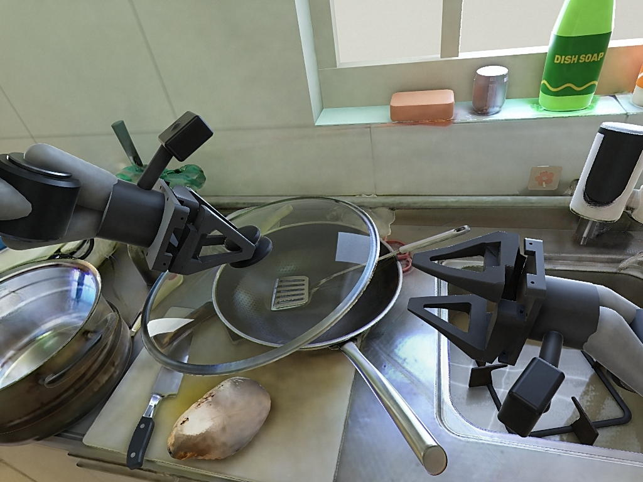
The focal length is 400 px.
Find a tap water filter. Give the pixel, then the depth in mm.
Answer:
[623,149], 498 mm

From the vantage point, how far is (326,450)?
55.5 centimetres

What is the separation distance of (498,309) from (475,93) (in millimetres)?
563

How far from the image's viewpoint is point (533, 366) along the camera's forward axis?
28.3 centimetres

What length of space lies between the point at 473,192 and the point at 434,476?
0.557 meters

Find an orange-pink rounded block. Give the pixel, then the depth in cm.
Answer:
(430, 102), 75.0 cm

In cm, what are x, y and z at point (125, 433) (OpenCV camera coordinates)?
(-30.4, 29.8, 61.7)

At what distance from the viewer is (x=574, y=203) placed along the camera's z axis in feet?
1.842

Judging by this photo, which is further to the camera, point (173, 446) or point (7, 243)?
point (173, 446)

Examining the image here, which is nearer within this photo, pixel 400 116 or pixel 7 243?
pixel 7 243

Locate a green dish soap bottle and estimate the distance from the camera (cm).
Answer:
(593, 31), 63.1 cm

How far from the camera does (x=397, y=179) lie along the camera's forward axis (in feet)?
2.861

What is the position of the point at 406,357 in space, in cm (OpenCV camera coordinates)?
(14.1, 19.3, 65.9)

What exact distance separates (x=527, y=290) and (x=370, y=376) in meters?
0.256

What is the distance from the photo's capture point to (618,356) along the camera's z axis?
0.306 meters

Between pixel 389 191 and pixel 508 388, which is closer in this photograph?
pixel 508 388

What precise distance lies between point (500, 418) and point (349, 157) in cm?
65.4

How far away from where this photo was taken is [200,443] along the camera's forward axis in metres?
0.534

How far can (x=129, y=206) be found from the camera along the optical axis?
34.8 cm

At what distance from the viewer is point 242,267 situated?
0.432 metres

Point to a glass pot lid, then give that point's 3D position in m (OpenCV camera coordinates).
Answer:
(205,329), at (-0.113, 0.086, 0.387)
